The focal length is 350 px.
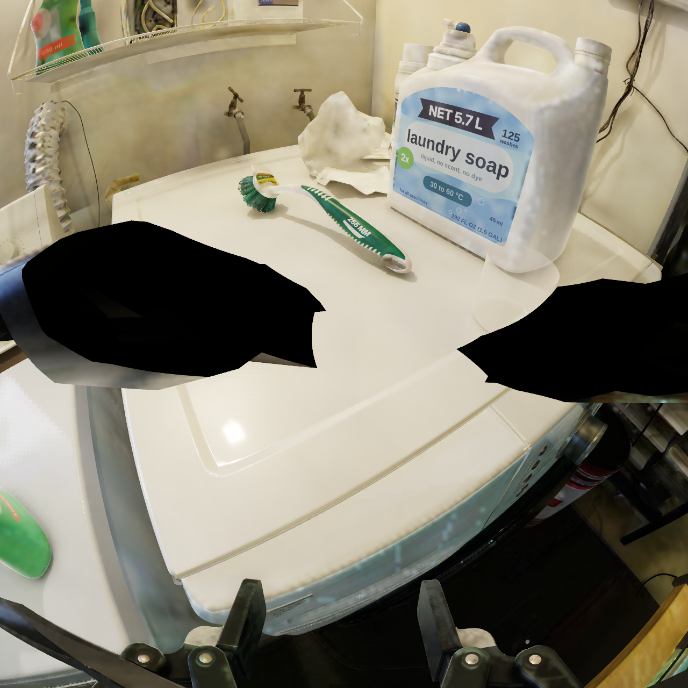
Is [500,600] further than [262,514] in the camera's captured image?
Yes

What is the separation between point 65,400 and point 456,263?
1.504 ft

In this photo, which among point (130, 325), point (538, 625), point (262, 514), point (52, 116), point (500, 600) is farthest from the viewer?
point (500, 600)

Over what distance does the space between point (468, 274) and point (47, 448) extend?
18.72 inches

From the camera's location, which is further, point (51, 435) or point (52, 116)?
point (52, 116)

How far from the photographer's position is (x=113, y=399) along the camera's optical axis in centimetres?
47.8

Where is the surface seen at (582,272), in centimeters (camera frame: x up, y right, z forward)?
(8.6, 28.6, 34.8)

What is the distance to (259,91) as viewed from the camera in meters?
0.76

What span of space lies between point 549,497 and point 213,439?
1.146ft

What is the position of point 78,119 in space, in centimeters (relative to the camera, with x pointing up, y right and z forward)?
(54.1, -63.9, 54.6)

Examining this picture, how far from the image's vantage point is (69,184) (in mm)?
634

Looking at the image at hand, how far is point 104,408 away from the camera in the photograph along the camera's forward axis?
41.8 cm

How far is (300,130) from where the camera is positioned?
90.9 centimetres

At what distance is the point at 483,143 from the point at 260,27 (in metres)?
0.58

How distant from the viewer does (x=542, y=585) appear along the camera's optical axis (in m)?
0.88

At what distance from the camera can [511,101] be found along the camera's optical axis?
0.760ft

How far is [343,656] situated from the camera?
2.498ft
